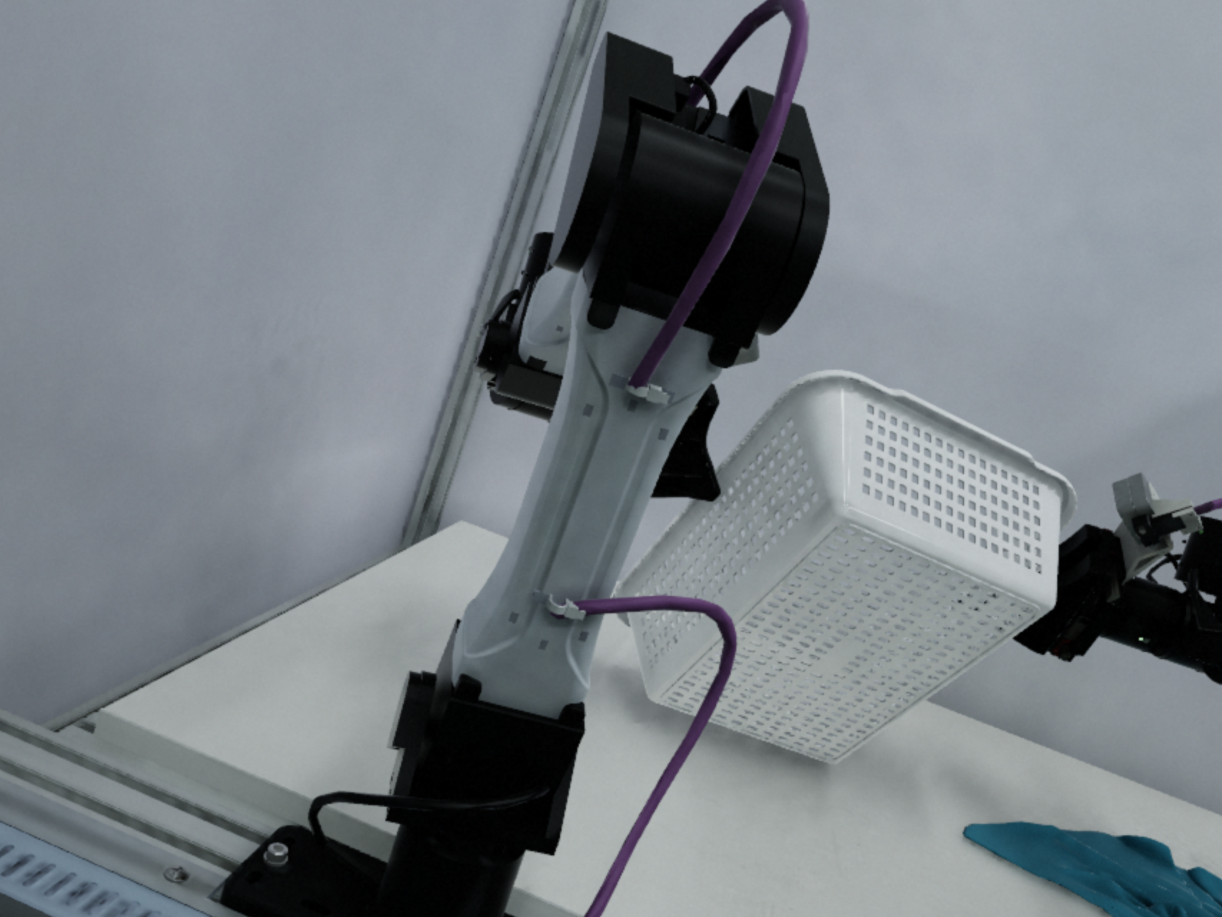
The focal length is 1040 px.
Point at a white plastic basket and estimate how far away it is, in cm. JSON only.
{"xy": [841, 439], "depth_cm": 72.2}
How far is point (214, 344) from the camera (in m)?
0.731
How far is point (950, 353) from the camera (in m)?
1.183
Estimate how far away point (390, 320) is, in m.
1.022
